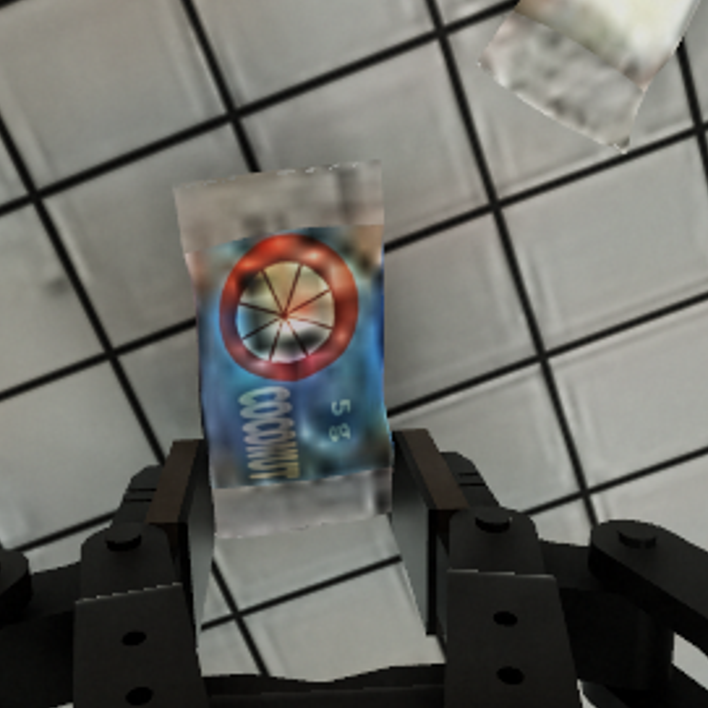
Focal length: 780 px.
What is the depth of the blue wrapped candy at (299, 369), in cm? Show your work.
Real size: about 7.1 cm
Edge pixels: (276, 170), (318, 527)
Apparent size = sqrt((318 - 276)^2 + (527 - 170)^2) = 359 px
Depth = focal length * real size / apparent size = 780 * 7.1 / 359 = 15.4 cm
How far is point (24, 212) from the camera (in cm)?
17.3
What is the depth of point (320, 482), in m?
0.154
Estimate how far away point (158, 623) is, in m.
0.083
